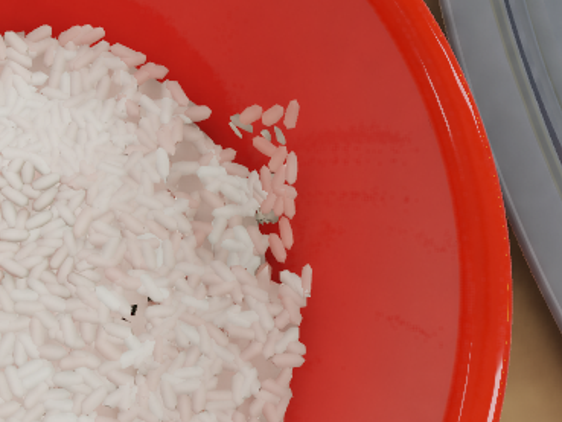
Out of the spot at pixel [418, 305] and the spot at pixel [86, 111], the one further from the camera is the spot at pixel [86, 111].
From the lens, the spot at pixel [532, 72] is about 17 centimeters away.
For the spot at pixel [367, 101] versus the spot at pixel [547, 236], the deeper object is the spot at pixel [547, 236].
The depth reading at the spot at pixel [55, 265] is 14 centimeters.
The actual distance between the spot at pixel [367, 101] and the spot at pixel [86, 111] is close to 4 centimeters.
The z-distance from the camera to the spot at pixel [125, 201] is 14 centimeters.
